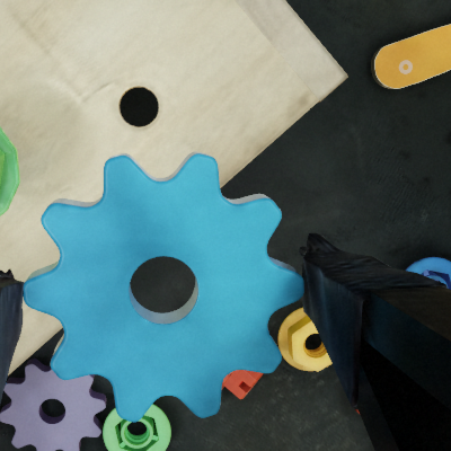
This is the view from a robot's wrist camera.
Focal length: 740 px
How far is the purple gear from the end of the gripper fingers? Tell me briefly.
That's about 249 mm.
